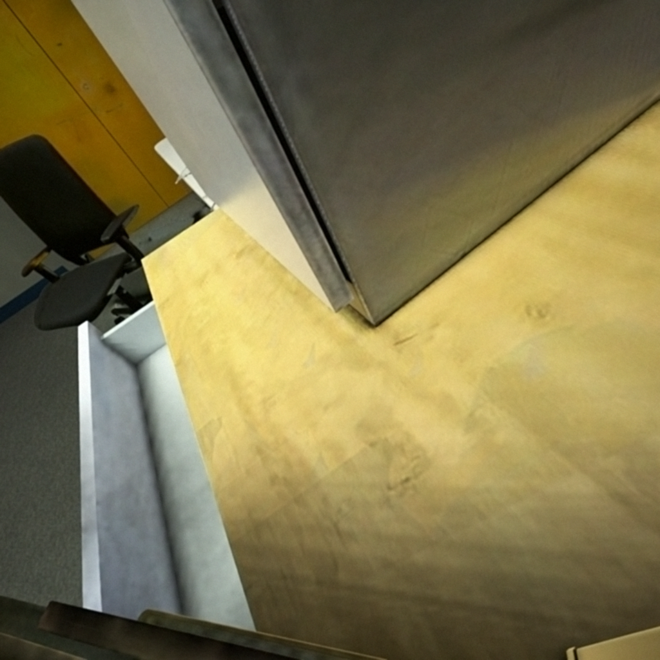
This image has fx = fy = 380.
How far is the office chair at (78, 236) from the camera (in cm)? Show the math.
Actual size ≈ 68.2 cm
Edges: (56, 149), (99, 315)
Size in the image = sqrt((99 - 56)^2 + (315 - 149)^2) = 171 px
Distance from the camera = focal length * actual size / size in the image = 380 * 68.2 / 171 = 151.6 cm
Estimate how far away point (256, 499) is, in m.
0.287
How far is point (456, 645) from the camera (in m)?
0.195
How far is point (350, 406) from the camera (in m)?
0.308
